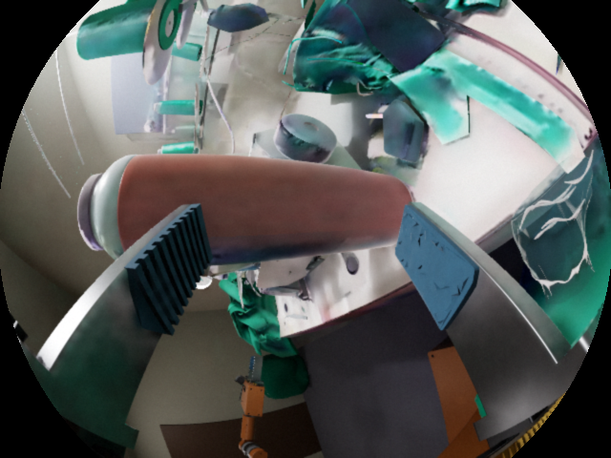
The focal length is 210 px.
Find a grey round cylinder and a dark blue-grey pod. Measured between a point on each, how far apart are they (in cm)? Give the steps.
Grey round cylinder: at (298, 136), depth ≈ 21.2 cm
Dark blue-grey pod: at (237, 15), depth ≈ 23.0 cm
Difference in the image plane ≈ 31.1 cm
Depth difference = 23.0 − 21.2 = 1.8 cm
Total distance = √(difference in the image plane² + depth difference²) = √(31.1² + 1.8²) = 31.2 cm
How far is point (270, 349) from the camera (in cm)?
68.9
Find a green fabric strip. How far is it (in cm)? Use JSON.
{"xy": [448, 107], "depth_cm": 14.4}
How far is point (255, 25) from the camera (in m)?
0.260
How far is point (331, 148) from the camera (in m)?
0.231
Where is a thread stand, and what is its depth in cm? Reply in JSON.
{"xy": [150, 59], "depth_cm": 11.5}
